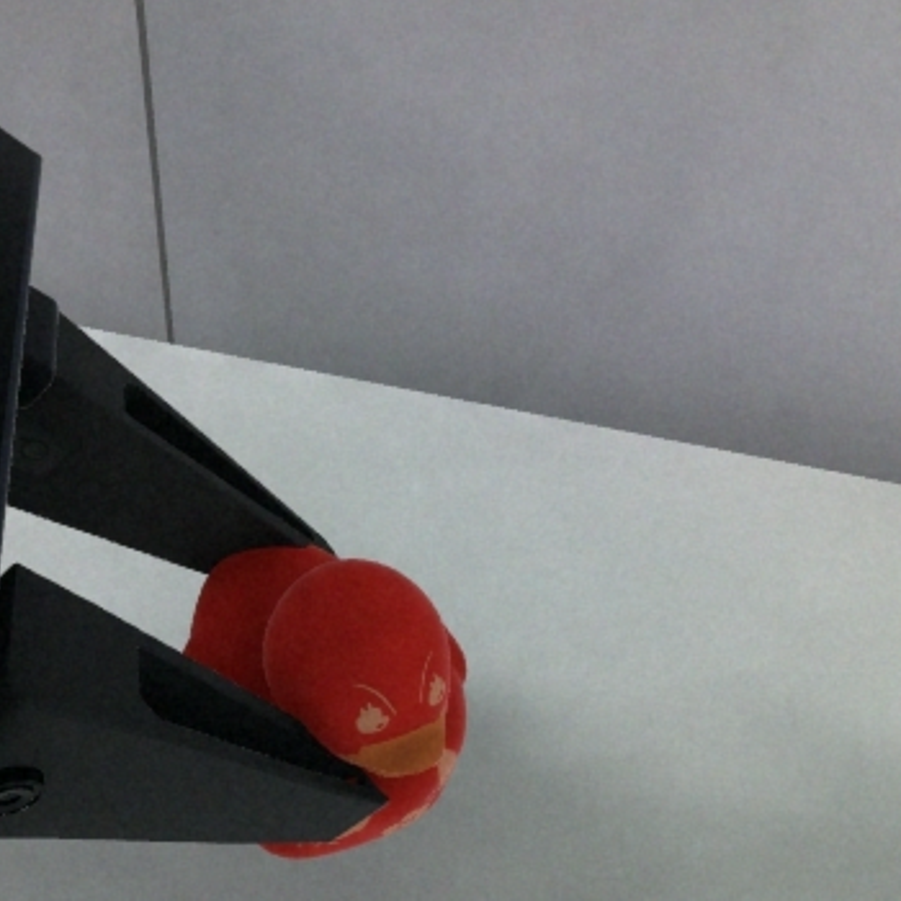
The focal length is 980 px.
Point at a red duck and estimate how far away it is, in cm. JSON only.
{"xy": [307, 639], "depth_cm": 12.9}
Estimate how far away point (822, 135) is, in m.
0.26
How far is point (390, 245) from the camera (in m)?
0.32
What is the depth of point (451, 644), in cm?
15.7
